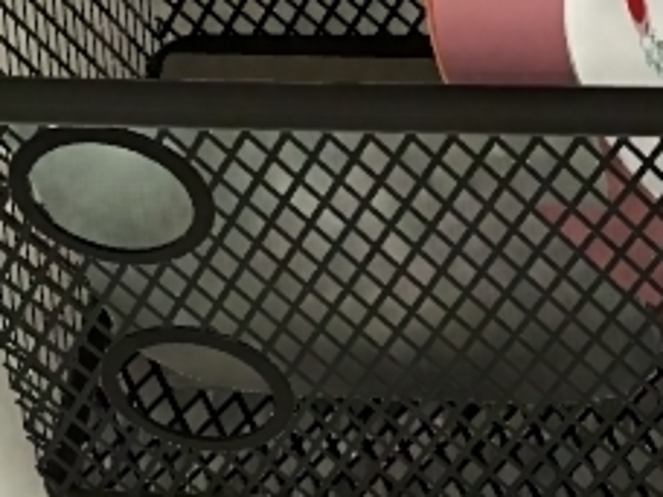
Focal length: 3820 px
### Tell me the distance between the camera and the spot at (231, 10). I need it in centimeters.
40.4

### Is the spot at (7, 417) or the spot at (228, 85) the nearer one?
spot at (228, 85)

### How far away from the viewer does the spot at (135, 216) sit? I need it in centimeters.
33.9

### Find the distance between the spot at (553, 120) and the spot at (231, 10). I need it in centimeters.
10.3

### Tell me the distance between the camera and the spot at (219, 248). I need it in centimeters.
34.2

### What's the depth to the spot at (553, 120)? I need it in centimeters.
30.6

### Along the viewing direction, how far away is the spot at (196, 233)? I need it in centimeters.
32.8

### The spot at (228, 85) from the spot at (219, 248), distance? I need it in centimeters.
3.2

